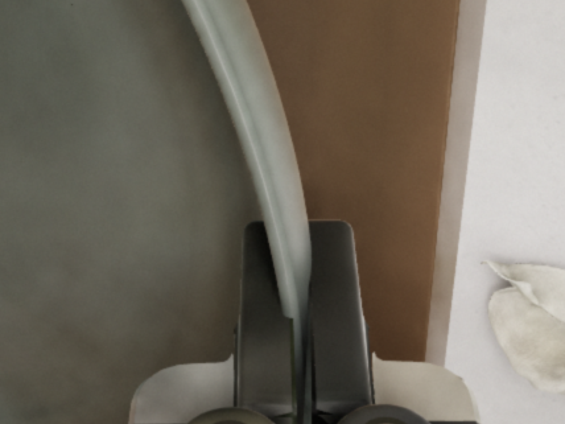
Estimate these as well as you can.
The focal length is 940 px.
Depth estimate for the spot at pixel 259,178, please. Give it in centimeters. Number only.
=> 10.6
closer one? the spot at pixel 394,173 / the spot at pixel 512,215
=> spot at pixel 394,173
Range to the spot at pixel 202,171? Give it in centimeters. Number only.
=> 15.1
